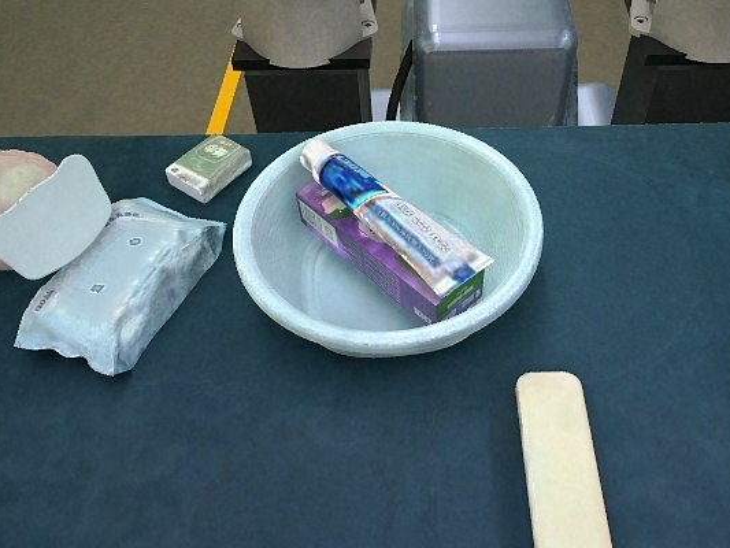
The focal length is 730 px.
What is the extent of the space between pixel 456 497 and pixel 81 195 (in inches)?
16.45

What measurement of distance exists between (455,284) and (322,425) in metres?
0.156

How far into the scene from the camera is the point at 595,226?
0.706 m

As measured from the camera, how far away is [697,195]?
0.723 meters

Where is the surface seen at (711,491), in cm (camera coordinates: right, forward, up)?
(25.4, 53.1, -15.9)

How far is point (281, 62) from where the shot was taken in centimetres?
89.3

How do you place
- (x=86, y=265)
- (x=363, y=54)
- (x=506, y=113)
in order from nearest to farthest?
(x=86, y=265)
(x=363, y=54)
(x=506, y=113)

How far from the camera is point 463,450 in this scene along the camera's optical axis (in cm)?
56.6

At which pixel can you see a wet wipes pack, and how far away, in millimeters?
(70,217), 656 millimeters

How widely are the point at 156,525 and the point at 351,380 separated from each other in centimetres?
18.4

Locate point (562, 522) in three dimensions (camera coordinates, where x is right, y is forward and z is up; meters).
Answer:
(0.136, 0.502, -0.171)

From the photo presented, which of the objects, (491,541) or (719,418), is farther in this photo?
(719,418)

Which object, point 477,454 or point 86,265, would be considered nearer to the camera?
point 477,454

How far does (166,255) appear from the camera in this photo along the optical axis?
0.659 meters

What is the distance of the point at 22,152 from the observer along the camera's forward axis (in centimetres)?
72.7

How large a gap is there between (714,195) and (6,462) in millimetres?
684

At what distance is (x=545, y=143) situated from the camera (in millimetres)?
788

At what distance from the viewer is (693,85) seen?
87.4 centimetres
